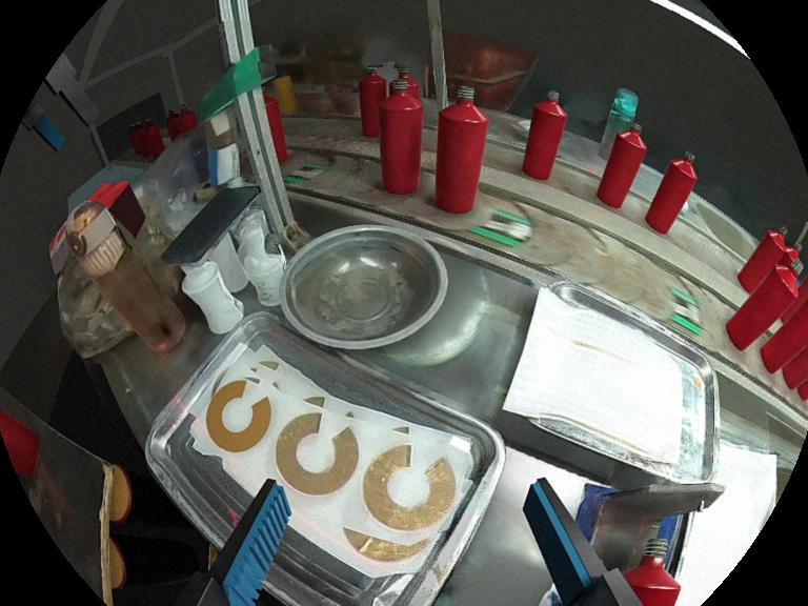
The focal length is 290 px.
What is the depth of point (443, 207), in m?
0.482
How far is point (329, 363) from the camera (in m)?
0.306
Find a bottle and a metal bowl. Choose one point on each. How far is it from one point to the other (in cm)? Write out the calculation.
Bottle: at (456, 126), depth: about 36.2 cm
Metal bowl: at (348, 307), depth: about 36.7 cm
Difference in the image plane: about 29.6 cm
Depth difference = 36.7 - 36.2 = 0.5 cm
Straight-line distance = sqrt(difference in the image plane^2 + depth difference^2) = sqrt(29.6^2 + 0.5^2) = 29.6 cm
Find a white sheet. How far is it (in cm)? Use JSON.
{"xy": [584, 374], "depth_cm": 26.5}
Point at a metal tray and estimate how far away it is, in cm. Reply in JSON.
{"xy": [705, 426], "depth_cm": 20.3}
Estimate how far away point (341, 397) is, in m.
0.291
